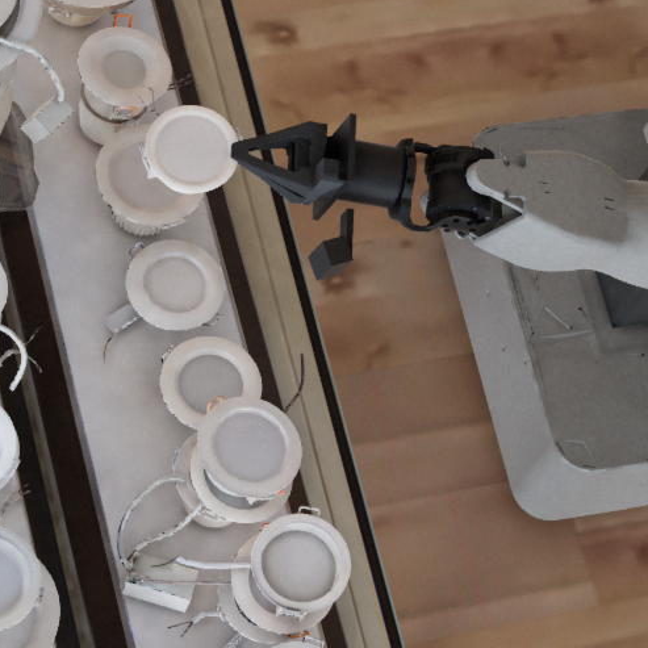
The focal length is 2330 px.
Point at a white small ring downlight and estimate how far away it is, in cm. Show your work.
Position in the image: (111, 99)
Opposite edges: (79, 108), (158, 43)
Size in pixels = √((158 − 79)² + (108 − 43)²) = 102 px
Physical size ≈ 10.2 cm
Distance from the camera = focal length × physical size ÷ size in pixels = 2330 × 10.2 ÷ 102 = 233.0 cm
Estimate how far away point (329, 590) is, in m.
2.04
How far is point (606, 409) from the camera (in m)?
2.96
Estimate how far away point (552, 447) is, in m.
2.93
